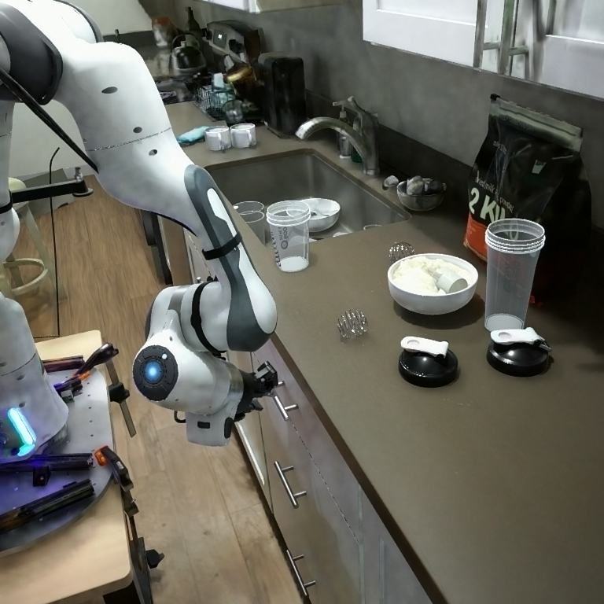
How far off is the tall clear bottle at pixel 524,237 from the spot at 293,278?
Answer: 47.7 centimetres
From the camera, how far is the clear container at pixel 289,259?
Answer: 129.4 centimetres
What's the depth of the spot at 484,391 in this frame?
Answer: 93.4 centimetres
Depth reading at the tall clear bottle at pixel 524,237?
Answer: 102.9 centimetres
